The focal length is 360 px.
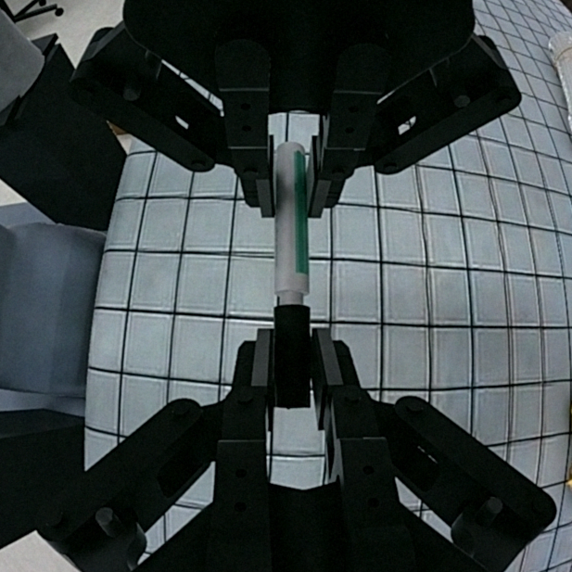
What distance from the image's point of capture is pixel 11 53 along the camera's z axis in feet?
0.861

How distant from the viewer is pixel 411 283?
25.7 cm

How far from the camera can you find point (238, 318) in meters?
0.247

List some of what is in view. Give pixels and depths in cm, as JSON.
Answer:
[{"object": "white marker", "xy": [296, 246], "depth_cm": 15.1}]

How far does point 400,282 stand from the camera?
0.842 feet

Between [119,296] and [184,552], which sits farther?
[119,296]

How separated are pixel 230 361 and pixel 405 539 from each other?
0.196 m

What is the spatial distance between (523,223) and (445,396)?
0.570 ft

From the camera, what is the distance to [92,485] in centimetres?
6.9

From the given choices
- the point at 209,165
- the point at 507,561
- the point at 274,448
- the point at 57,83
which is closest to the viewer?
the point at 507,561

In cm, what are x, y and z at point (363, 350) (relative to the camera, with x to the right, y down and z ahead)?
(5.5, 4.5, 24.3)

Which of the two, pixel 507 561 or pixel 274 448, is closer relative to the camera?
pixel 507 561

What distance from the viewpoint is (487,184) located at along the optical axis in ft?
0.925

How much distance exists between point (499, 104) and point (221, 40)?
0.075 metres

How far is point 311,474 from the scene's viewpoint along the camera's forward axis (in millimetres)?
221

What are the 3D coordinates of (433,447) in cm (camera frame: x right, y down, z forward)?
(4.0, 4.3, 8.4)

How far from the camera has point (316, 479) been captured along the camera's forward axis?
0.220m

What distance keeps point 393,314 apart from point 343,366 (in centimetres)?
13.9
